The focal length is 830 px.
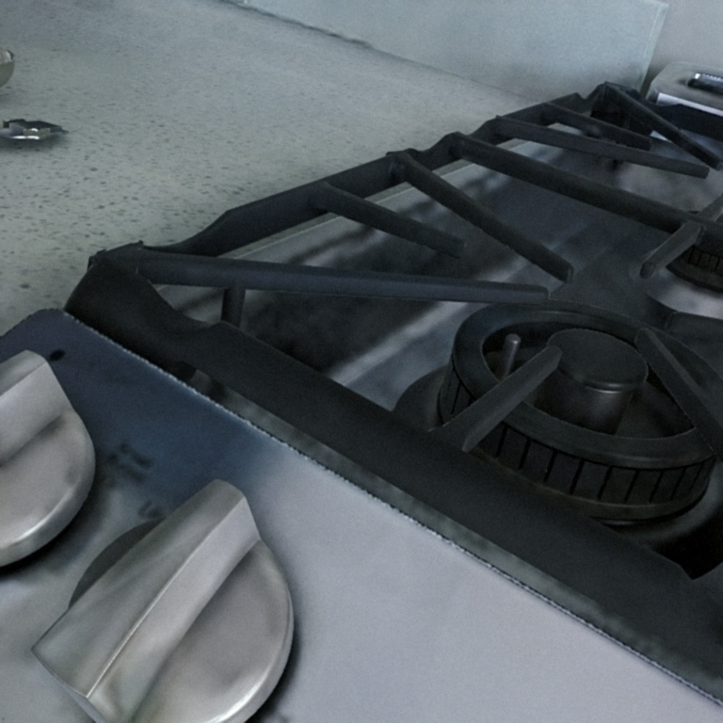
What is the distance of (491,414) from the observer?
0.793 feet

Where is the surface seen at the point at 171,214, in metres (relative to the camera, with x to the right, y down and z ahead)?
(-0.098, -0.076, 0.431)

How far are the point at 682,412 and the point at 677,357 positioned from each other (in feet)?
0.081

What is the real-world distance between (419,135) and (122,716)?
0.517 metres

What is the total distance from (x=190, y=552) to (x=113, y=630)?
2.1cm

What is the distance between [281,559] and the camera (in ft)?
0.675

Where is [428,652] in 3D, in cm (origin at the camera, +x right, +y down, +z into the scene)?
(1.5, 6.6, 18.8)

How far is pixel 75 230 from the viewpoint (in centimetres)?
39.9

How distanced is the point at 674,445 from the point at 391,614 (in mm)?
152

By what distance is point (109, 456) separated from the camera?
0.229 meters

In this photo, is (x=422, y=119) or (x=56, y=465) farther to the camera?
(x=422, y=119)

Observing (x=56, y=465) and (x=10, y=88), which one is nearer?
(x=56, y=465)

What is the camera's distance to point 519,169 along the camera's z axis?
44.7 centimetres

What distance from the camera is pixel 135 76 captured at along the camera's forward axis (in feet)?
2.063

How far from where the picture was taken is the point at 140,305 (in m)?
0.268

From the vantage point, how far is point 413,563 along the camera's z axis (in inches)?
7.99

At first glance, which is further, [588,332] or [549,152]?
[549,152]
